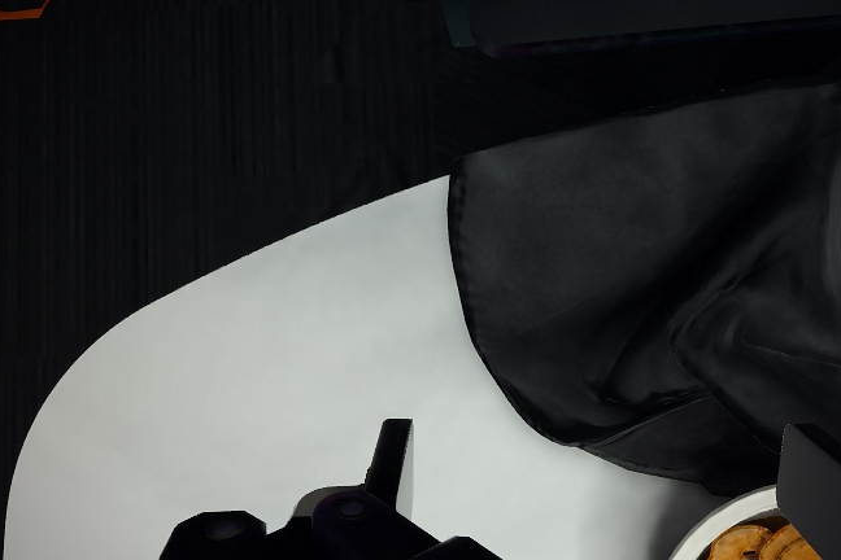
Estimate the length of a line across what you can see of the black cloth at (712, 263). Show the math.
True span ≈ 22.2 cm
Endpoints: (703, 94), (725, 497)
Span in the image = √((725 - 703)² + (497 - 94)²) = 404 px
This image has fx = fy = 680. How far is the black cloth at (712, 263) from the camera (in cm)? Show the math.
Depth = focal length × true span / span in the image = 680 × 22.2 / 404 = 37.4 cm
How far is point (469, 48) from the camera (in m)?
1.161
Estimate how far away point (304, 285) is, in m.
0.394
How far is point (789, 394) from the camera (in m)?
0.361
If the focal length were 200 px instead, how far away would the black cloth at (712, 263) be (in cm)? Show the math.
Depth = focal length × true span / span in the image = 200 × 22.2 / 404 = 11.0 cm
